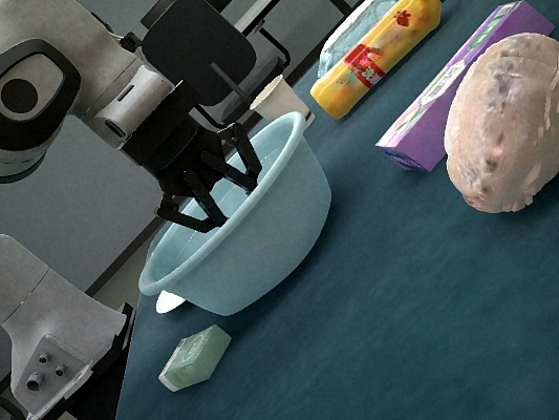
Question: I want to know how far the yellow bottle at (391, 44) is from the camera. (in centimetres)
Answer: 103.0

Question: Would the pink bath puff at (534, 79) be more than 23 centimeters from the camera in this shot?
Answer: Yes.

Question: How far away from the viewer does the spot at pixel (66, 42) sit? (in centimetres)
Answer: 75.0

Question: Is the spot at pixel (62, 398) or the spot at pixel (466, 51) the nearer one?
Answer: spot at pixel (466, 51)

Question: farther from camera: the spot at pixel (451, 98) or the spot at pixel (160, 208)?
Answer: spot at pixel (160, 208)

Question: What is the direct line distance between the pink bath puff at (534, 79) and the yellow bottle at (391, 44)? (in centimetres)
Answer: 56.6

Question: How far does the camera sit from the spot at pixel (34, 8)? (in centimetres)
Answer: 74.4

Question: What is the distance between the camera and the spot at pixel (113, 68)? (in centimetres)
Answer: 76.7

